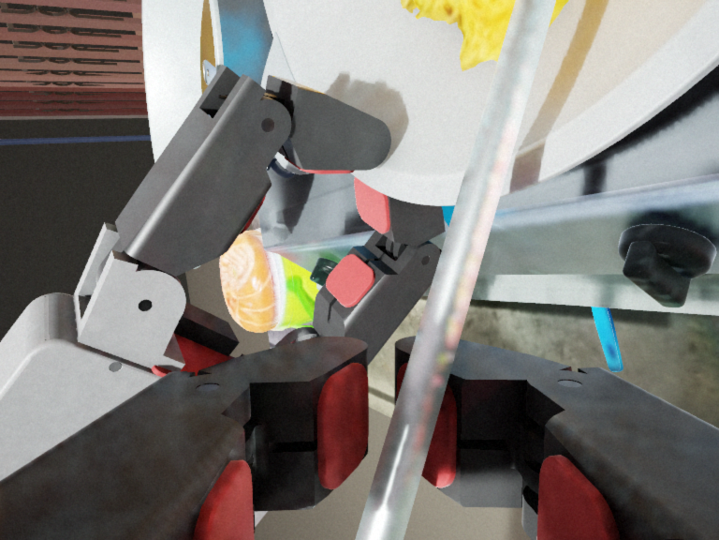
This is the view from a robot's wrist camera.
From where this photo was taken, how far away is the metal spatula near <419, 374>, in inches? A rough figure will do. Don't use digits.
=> Five inches
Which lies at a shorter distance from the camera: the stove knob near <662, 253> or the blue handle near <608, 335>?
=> The stove knob
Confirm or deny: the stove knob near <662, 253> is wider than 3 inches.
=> No
